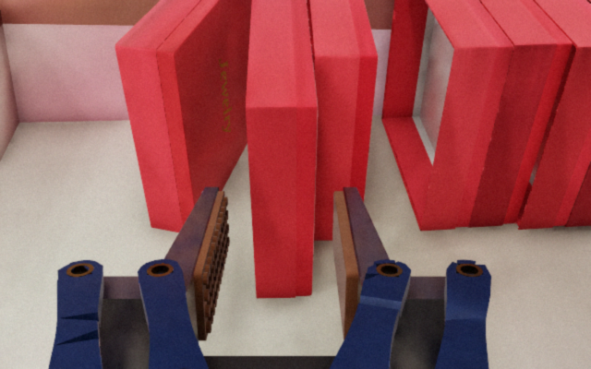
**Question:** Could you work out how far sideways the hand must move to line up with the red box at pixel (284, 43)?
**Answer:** To line the gripper up with the red box at pixel (284, 43), it needs to move 0.1 centimeters to the right.

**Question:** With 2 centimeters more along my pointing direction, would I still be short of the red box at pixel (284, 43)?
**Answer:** yep

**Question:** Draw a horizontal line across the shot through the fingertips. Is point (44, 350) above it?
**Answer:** Nope.

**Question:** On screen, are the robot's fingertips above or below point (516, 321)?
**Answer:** In the 2D image, the robot's fingertips are above point (516, 321).

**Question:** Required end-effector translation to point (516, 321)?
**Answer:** From the current fingertip position, point (516, 321) is reached by moving 9.0 centimeters to the right, 5.2 centimeters down and 1.6 centimeters forward.

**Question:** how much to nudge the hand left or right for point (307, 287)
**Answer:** The side-to-side move that centers the gripper on point (307, 287) is 0.9 centimeters to the right.

